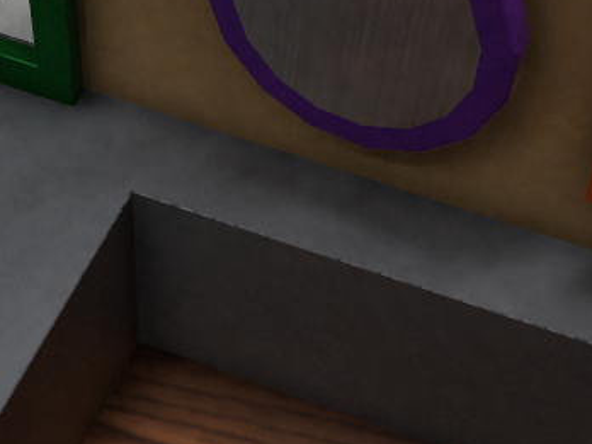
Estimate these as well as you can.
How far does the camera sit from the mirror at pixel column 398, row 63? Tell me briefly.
The depth is 240 mm.
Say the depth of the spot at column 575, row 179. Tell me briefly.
The depth is 266 mm.
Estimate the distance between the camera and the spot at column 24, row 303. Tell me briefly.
Somewhere near 262 mm.
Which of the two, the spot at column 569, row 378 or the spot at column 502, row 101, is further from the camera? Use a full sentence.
The spot at column 569, row 378 is the more distant one.
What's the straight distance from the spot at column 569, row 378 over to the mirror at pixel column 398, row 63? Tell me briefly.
Best guess: 76 mm.
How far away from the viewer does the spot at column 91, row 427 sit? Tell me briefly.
Around 306 mm.
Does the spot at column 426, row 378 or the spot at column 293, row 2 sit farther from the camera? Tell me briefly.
Looks like the spot at column 426, row 378.
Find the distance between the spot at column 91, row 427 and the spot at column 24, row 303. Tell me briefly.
53 mm or so.
